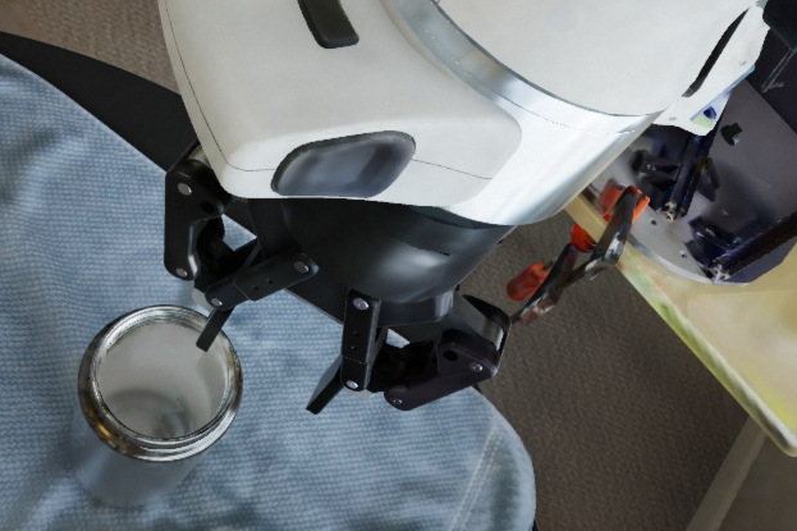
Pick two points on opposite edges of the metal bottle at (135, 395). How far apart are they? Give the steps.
Real size ≈ 8.3 cm
Edges: (85, 349), (203, 457)
Apparent size = sqrt((203 - 85)^2 + (457 - 349)^2) = 160 px
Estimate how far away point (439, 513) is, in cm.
65.2
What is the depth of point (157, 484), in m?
0.475
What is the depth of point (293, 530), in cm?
60.6
